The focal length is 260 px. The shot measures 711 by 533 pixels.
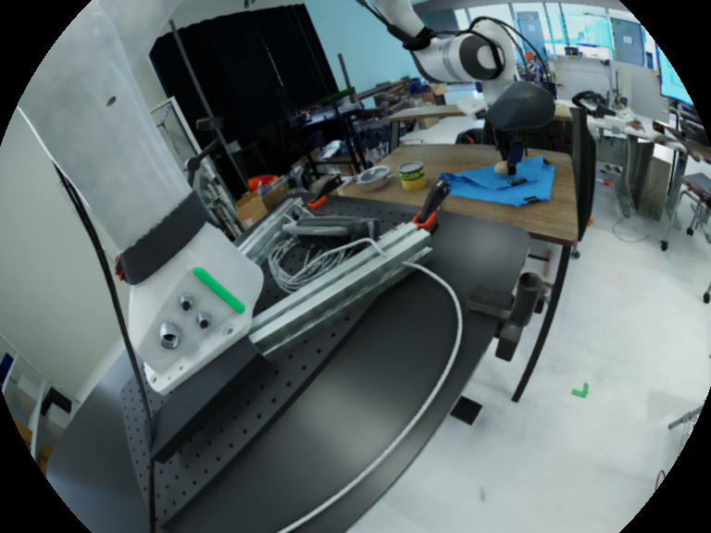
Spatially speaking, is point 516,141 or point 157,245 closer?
point 157,245

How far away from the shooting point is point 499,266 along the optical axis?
0.950 ft

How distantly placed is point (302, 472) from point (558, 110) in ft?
2.993

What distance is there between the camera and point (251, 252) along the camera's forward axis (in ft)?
1.370

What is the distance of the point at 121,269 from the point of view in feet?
0.657

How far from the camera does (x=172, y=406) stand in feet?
0.667

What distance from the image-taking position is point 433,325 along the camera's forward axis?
26.6 cm

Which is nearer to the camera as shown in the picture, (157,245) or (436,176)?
(157,245)

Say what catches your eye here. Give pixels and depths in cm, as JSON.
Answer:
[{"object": "can", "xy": [415, 181], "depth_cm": 60.8}]

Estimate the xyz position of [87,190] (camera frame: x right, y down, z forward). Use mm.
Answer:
(-243, -69, 136)

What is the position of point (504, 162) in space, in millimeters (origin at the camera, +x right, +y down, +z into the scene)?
(351, -246, 507)

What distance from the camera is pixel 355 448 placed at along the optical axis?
7.64 inches

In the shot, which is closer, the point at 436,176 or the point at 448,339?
the point at 448,339

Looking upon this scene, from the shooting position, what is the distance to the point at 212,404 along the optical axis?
203 millimetres

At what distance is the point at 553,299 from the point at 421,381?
2.239ft

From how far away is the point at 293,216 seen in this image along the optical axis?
1.585 feet

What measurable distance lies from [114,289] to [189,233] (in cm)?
12.9

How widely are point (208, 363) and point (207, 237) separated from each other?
0.137 metres
